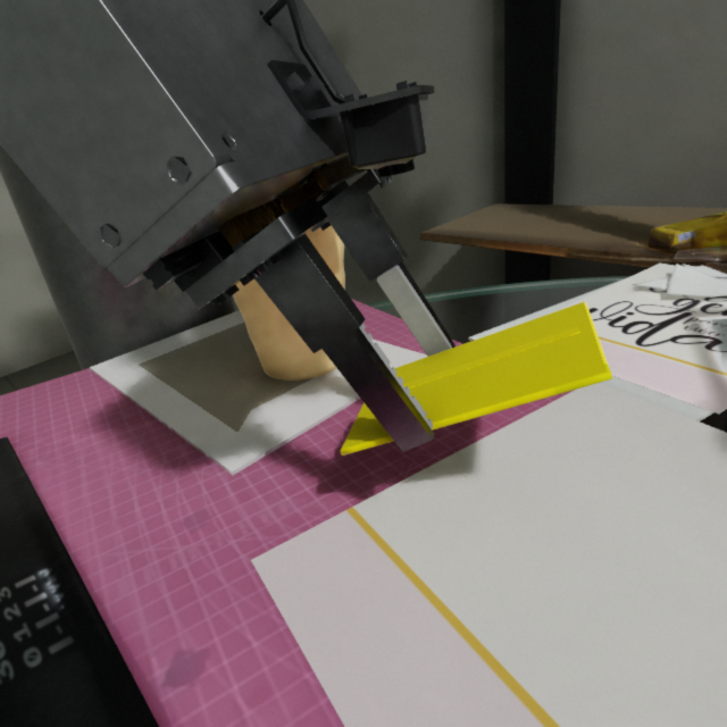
> Estimate the camera's range to the white paper scraps at (709, 289). In centimetres, please. No need to be exact.
Around 38 cm.
> Estimate the camera's range to the yellow rectangular sheet at (491, 366). In centimetres, please. No need to be exact.
Around 19 cm.
> Estimate the camera's range to the yellow package at (709, 236). In centimetres, please. No need to be exact.
Around 56 cm.
